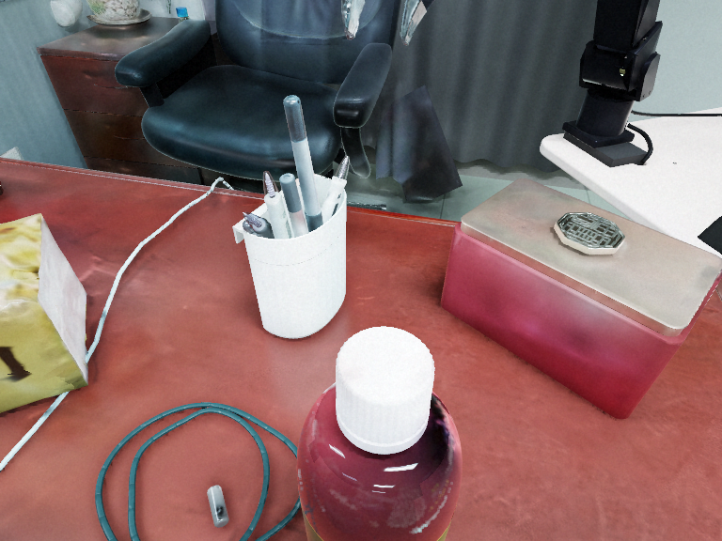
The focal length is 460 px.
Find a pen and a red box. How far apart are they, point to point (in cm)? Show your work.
Pen: pixel (295, 202), depth ≈ 27.3 cm
Red box: pixel (483, 281), depth ≈ 33.1 cm
Offset in the image plane ≈ 13.7 cm
Depth offset = 33.1 - 27.3 = 5.8 cm
Total distance = √(offset in the image plane² + depth offset²) = √(13.7² + 5.8²) = 14.9 cm
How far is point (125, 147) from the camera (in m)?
1.505
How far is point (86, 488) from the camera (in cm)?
26.7
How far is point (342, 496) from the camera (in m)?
0.137
